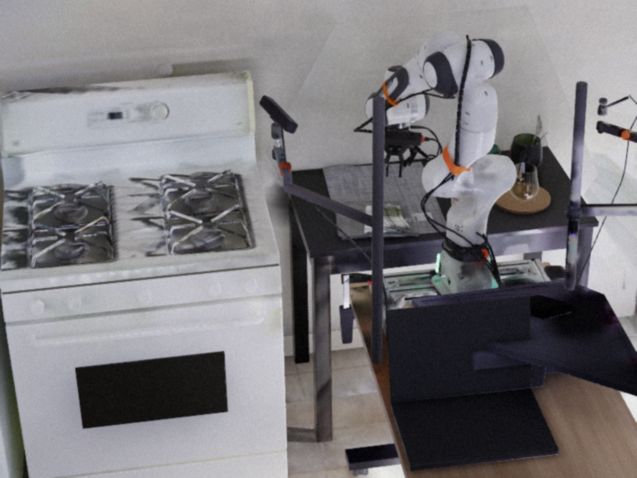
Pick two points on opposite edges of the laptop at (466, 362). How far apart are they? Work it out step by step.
True span ≈ 40.7 cm
Endpoints: (460, 303), (478, 463)
Apparent span = √((478 - 460)² + (463 - 303)²) = 161 px
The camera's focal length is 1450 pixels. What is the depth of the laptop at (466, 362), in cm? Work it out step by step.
Depth = focal length · true span / apparent span = 1450 · 40.7 / 161 = 366.6 cm
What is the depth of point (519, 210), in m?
4.477
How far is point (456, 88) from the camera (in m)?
3.718
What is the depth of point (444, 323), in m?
3.646
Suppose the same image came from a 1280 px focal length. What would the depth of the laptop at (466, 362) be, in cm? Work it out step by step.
Depth = focal length · true span / apparent span = 1280 · 40.7 / 161 = 323.6 cm
